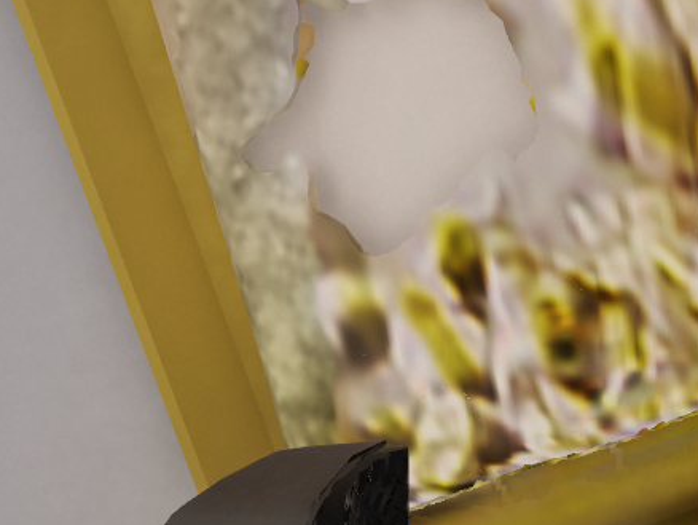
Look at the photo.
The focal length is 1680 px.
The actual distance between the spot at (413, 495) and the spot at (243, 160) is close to 6.3 cm.
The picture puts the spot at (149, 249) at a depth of 29.0 cm.
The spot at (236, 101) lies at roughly 27.9 cm from the camera.
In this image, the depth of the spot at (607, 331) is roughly 26.0 cm.
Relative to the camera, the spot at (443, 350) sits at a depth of 27.1 cm.
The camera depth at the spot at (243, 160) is 28.1 cm.
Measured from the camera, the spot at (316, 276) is 27.8 cm away.
